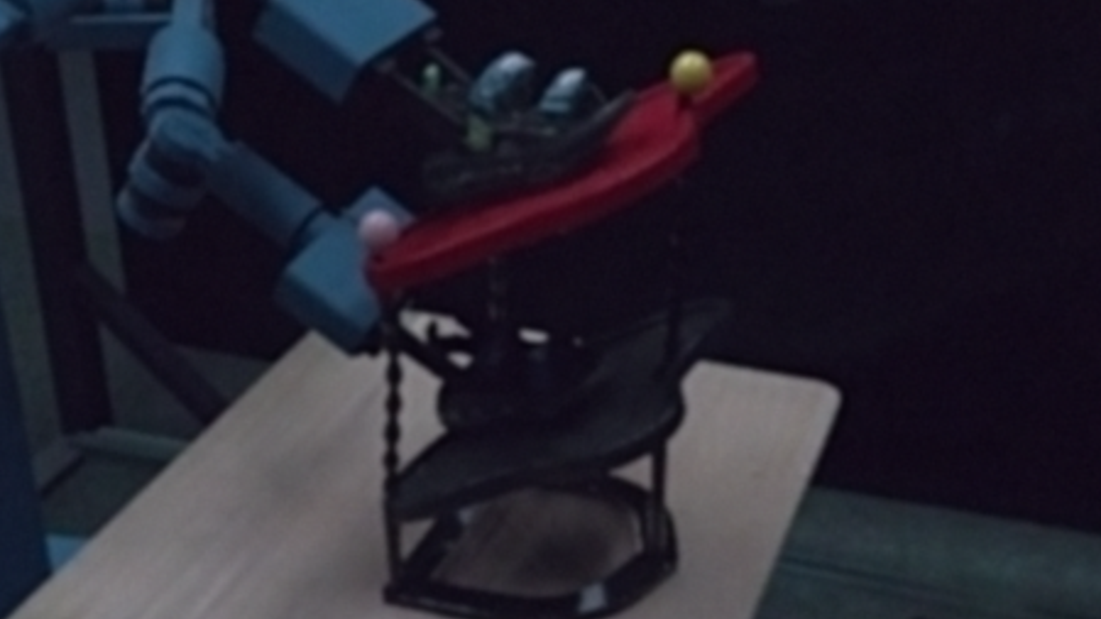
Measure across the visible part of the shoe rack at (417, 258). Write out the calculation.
True size: about 28.9 cm
Edge pixels: (379, 317), (711, 350)
Apparent size = sqrt((711 - 379)^2 + (350 - 317)^2) = 334 px
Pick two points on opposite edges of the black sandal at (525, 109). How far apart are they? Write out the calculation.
True size: about 10.3 cm
Edge pixels: (517, 56), (537, 183)
Apparent size = sqrt((537 - 517)^2 + (183 - 56)^2) = 129 px
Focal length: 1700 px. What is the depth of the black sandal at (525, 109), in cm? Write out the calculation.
Distance = focal length * true size / apparent size = 1700 * 10.3 / 129 = 135.7 cm
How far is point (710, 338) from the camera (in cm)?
146.0
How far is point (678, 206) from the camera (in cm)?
134.6
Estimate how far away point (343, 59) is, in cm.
127.4
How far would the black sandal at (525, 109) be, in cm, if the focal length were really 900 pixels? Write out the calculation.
Distance = focal length * true size / apparent size = 900 * 10.3 / 129 = 71.9 cm
